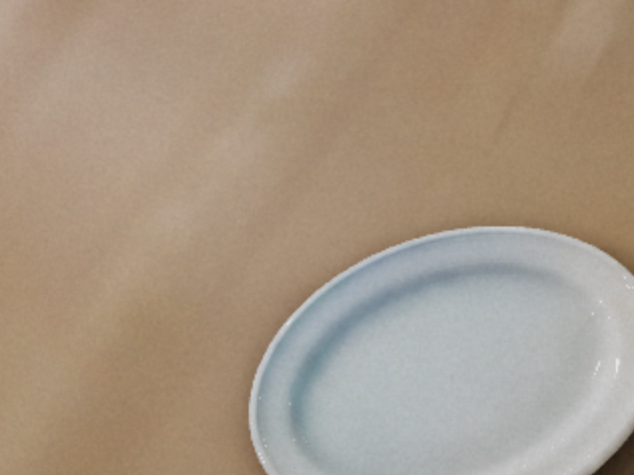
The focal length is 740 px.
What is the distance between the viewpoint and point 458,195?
0.39 metres

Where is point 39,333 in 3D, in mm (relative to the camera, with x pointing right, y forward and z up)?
(-146, 380, -50)

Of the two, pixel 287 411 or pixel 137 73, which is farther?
pixel 137 73

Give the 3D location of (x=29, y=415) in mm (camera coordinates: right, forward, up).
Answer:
(-142, 357, -88)

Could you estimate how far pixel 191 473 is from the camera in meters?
0.33

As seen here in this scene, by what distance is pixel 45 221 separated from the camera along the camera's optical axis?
1.367 feet

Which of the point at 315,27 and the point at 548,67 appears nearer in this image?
the point at 548,67

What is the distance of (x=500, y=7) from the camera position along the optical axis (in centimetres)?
44.6

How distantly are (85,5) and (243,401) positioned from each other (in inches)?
12.51

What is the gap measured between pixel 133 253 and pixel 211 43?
6.11 inches

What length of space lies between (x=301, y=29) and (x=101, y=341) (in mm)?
228

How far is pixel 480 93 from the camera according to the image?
16.38 inches

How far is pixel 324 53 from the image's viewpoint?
0.45m

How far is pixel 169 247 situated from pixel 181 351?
0.202 feet

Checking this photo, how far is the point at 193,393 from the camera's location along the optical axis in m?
0.35

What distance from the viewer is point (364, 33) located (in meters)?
0.45

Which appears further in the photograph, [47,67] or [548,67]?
[47,67]
